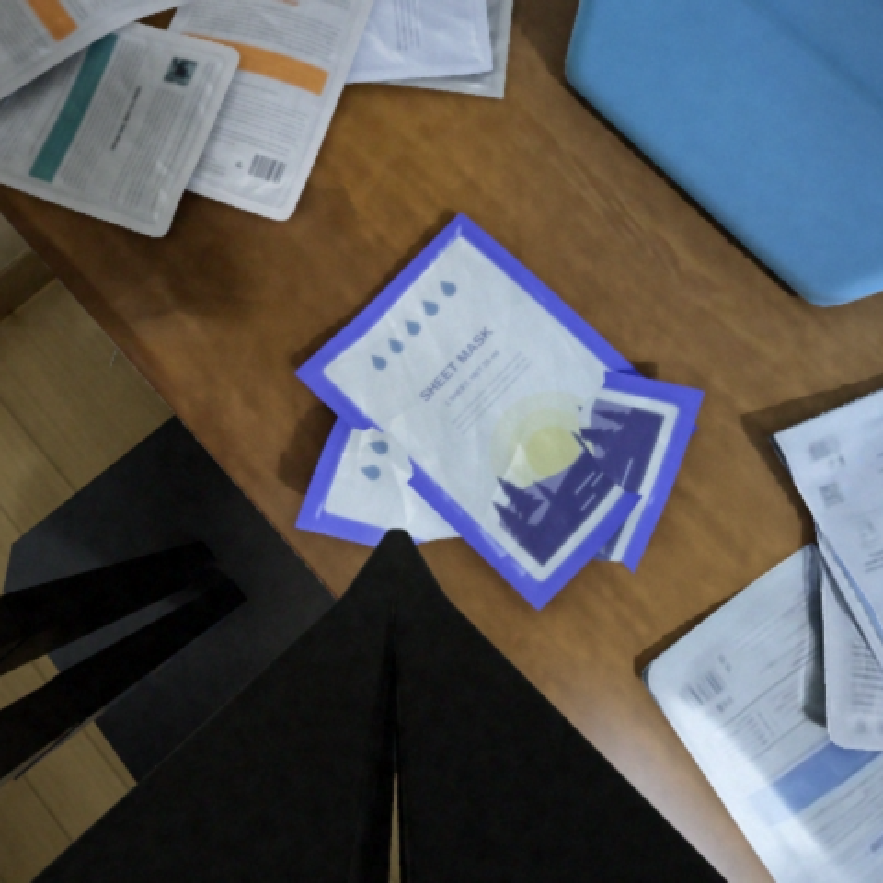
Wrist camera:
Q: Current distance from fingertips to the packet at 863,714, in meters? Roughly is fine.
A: 0.25 meters
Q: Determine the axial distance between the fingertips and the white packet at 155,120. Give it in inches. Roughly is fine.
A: 7 inches
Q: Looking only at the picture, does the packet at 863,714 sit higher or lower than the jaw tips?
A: lower
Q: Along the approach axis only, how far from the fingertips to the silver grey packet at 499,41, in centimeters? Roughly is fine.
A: 22 centimeters
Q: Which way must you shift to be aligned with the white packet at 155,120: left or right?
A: left
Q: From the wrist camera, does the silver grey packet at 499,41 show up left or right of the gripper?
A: right
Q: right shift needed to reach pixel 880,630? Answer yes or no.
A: yes
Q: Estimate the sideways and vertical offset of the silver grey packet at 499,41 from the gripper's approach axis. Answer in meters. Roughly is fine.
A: 0.06 meters to the right and 0.19 meters up
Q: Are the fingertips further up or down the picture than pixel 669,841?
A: up
